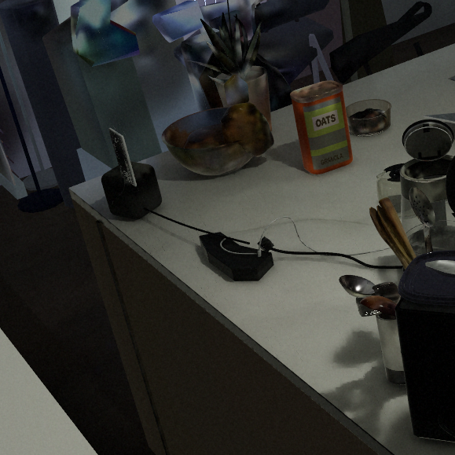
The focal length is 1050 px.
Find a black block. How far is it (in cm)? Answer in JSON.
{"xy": [233, 262], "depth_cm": 229.6}
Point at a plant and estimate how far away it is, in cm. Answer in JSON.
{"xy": [227, 48], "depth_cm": 285.9}
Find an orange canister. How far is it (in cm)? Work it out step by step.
Pixel: (316, 129)
Opposite edges: (314, 83), (331, 170)
Size in pixels = sqrt((331 - 314)^2 + (170 - 83)^2) = 89 px
Actual size ≈ 22.2 cm
Distance from the camera = focal length * actual size / size in pixels = 1050 * 22.2 / 89 = 261.9 cm
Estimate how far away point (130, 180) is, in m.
2.357
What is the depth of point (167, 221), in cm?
260.1
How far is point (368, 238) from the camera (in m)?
2.363
